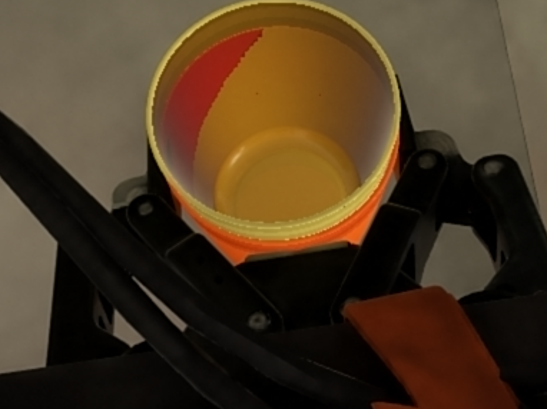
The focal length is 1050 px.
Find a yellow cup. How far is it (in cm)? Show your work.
Position in the image: (221, 105)
Endpoints: (153, 77), (389, 156)
Size in the image = √((389 - 153)² + (156 - 77)²) = 249 px
Real size ≈ 7.9 cm
Distance from the camera = focal length · real size / size in the image = 1050 · 7.9 / 249 = 33.3 cm
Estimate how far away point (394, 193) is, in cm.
30.6
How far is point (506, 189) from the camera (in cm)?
30.3
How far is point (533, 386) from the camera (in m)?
0.17
